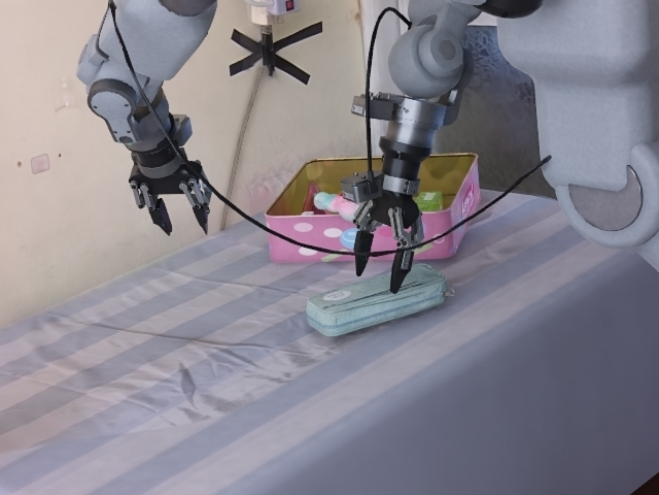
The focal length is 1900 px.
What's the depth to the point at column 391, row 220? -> 2.46 m
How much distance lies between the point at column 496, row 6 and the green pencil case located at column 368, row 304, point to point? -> 0.55 m
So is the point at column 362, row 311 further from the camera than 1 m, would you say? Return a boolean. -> true
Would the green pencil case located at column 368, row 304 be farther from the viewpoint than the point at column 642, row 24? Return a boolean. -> true
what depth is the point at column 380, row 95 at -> 2.44 m
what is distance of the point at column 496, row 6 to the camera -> 2.07 m
